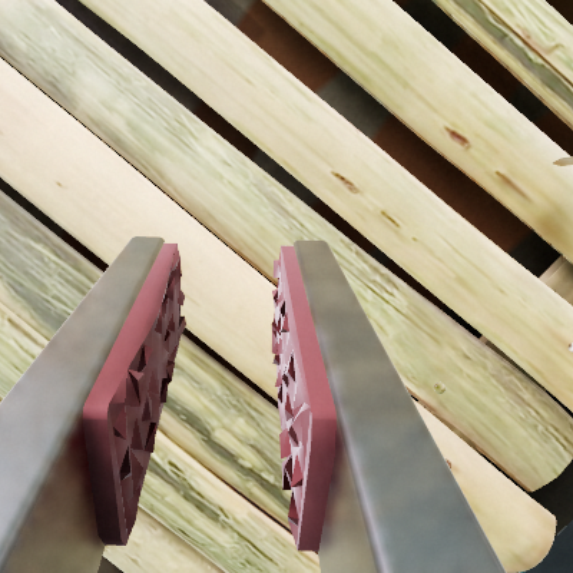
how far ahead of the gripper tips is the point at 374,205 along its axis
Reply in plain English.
Estimated 8.2 centimetres.
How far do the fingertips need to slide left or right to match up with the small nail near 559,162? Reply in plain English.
Roughly 6.3 centimetres to the right for the small nail near 559,162.
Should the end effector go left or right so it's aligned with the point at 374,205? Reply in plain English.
The point at 374,205? right.
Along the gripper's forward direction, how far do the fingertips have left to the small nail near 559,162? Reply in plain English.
Estimated 2.3 centimetres.
